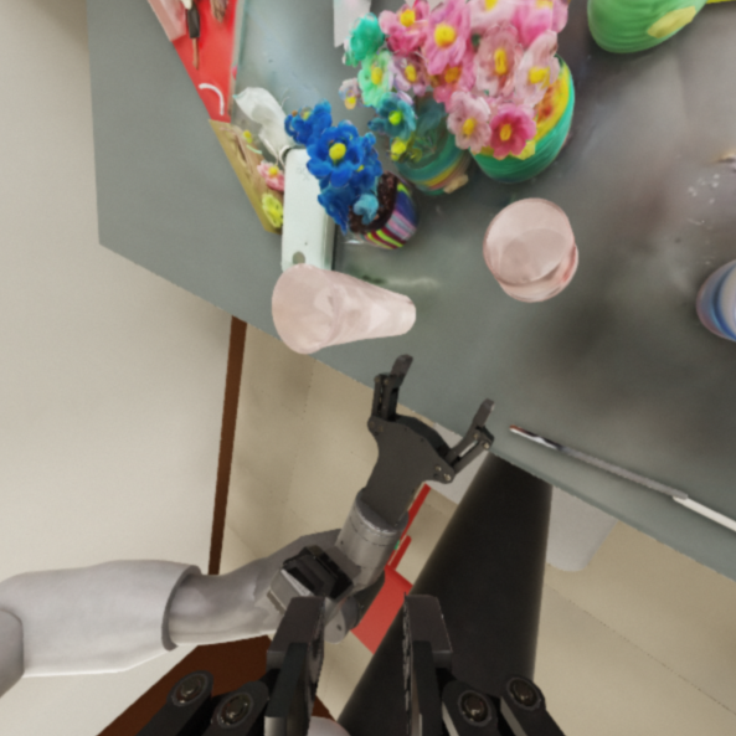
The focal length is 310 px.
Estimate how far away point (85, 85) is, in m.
0.936
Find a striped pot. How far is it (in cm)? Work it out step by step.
Pixel: (363, 204)
Opposite edges: (302, 106), (401, 246)
Span in the image = √((401 − 302)² + (246 − 106)²) = 171 px
Real span ≈ 15.0 cm
Distance = focal length × real span / span in the image = 310 × 15.0 / 171 = 27.2 cm
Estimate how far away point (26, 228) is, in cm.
95.3
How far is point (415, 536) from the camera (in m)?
1.331
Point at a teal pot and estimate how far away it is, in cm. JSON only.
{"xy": [519, 102], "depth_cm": 20.7}
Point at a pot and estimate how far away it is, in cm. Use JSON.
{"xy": [427, 171], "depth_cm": 26.9}
